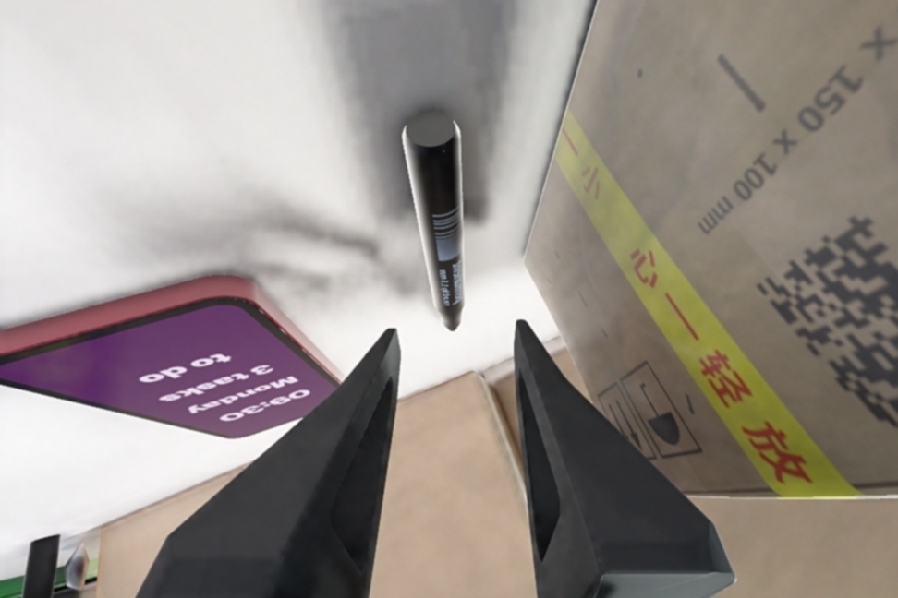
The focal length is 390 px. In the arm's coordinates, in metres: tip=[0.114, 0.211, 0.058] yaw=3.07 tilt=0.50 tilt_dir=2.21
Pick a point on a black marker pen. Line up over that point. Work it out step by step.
Black marker pen: at (443, 182)
Where the gripper would land: (433, 271)
Offset right in the image ≈ 0.007 m
Offset up in the image ≈ 0.048 m
Image right, in the arm's axes = (cos(yaw), sin(yaw)) = (cos(3.07), sin(3.07)) = (-0.997, 0.072)
Image up, in the arm's axes = (-sin(yaw), cos(yaw)) = (-0.072, -0.997)
Move = offset right × image right + offset up × image up = 0.007 × (-0.997, 0.072) + 0.048 × (-0.072, -0.997) = (-0.010, -0.047) m
New position = tip + move = (0.114, 0.211) + (-0.010, -0.047) = (0.104, 0.164) m
Distance to move = √((-0.010)² + (-0.047)²) = 0.048 m
Lined up already (within 0.02 m)? 0.048 ≥ 0.02, so no
